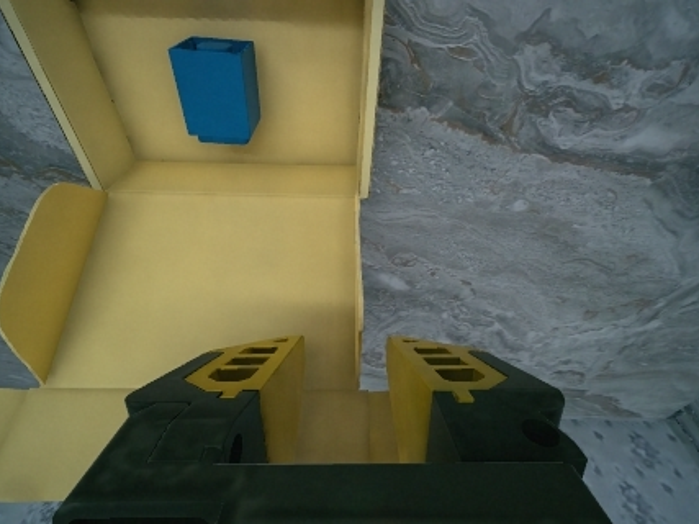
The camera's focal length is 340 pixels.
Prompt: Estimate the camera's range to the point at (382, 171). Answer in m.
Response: 0.227 m

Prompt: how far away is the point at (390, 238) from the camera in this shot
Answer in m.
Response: 0.265 m

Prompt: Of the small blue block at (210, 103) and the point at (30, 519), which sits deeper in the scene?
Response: the point at (30, 519)

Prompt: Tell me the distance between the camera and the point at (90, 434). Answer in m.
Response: 0.136 m

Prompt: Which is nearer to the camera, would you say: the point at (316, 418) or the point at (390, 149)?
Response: the point at (316, 418)

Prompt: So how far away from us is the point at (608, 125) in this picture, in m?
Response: 0.209 m

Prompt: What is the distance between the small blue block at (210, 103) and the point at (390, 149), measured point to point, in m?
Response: 0.108 m

